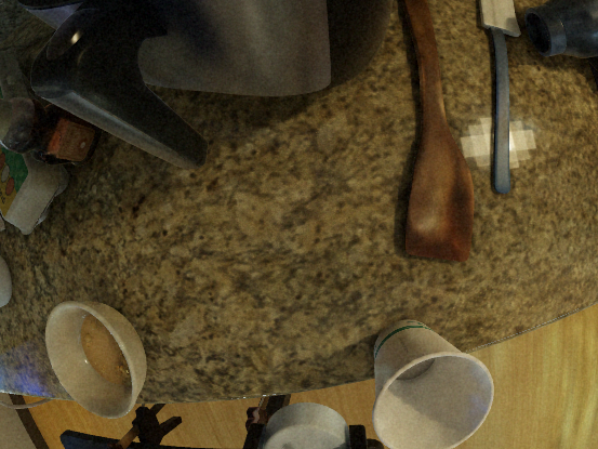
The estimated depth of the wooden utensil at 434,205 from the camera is 10.6 in.
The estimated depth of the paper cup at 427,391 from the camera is 9.9 in.
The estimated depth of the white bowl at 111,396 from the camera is 11.3 in.
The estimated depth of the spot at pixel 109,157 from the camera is 12.4 in.
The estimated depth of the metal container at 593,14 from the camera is 6.8 in.
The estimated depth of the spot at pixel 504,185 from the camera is 10.4 in.
